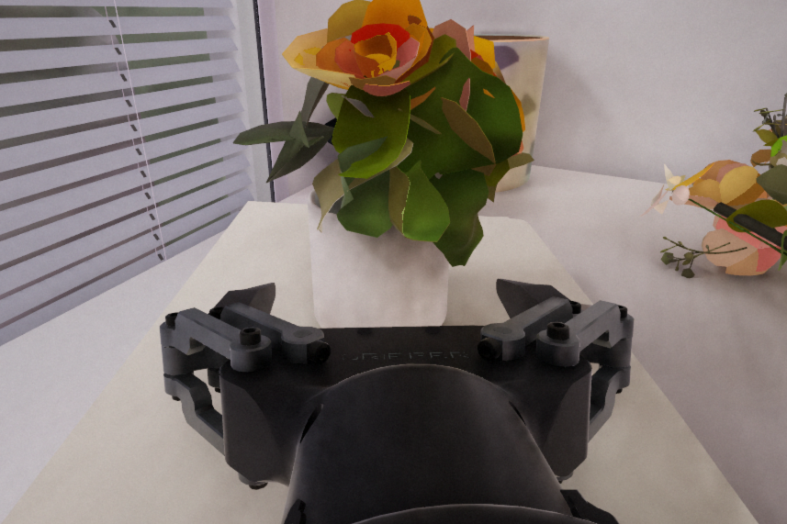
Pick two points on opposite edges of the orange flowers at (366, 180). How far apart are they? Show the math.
Actual span ≈ 12.9 cm
Edge pixels: (312, 278), (455, 22)
Apparent span = √((455 − 312)² + (278 − 22)²) = 293 px
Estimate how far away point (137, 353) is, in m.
0.231
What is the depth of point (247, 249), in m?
0.329
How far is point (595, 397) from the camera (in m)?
0.142
